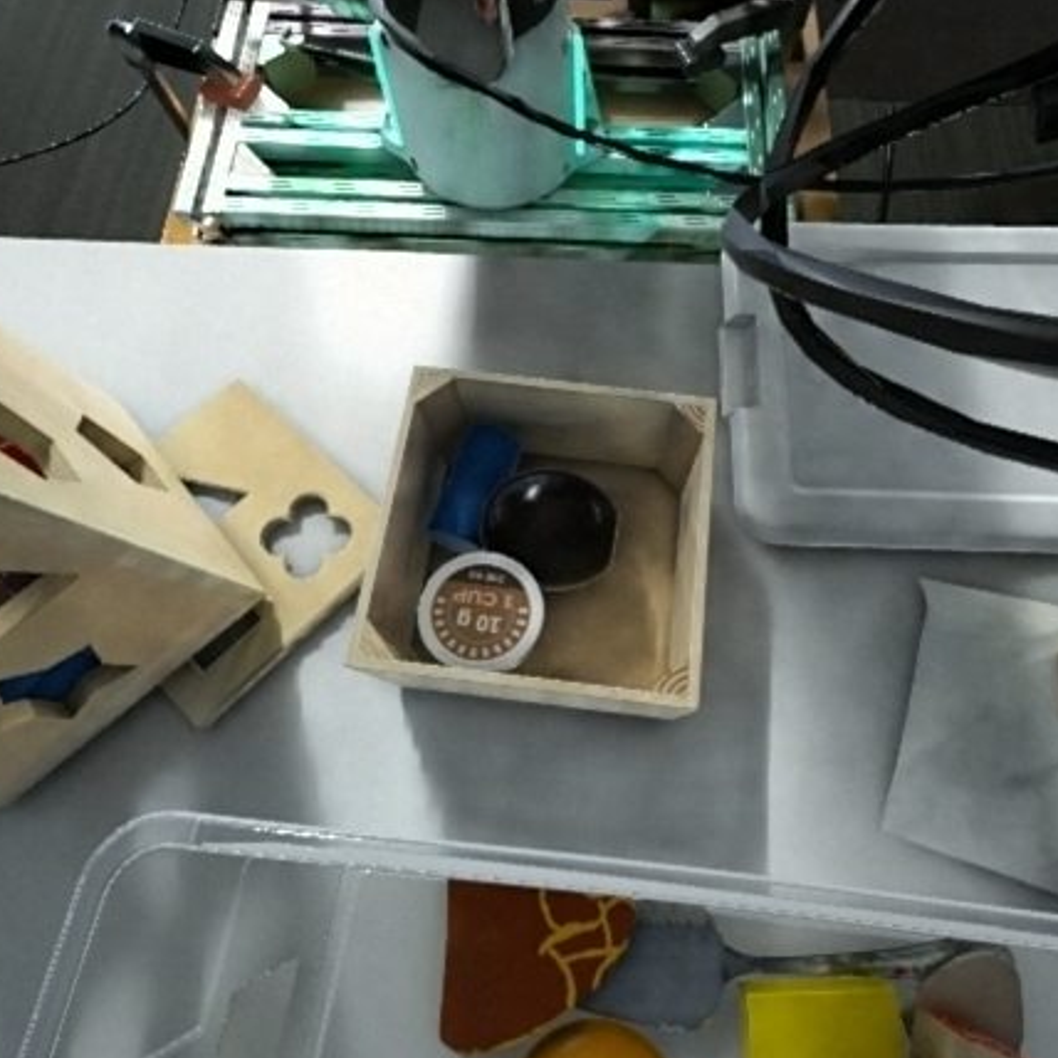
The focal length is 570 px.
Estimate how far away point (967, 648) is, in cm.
27.1
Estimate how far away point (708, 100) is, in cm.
54.3
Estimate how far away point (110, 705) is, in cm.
24.8
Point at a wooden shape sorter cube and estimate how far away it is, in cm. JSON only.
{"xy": [124, 557], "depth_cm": 19.5}
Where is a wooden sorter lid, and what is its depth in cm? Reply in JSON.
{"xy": [218, 443], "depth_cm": 29.6}
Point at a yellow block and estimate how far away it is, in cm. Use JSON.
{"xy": [854, 1014], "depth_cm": 21.9}
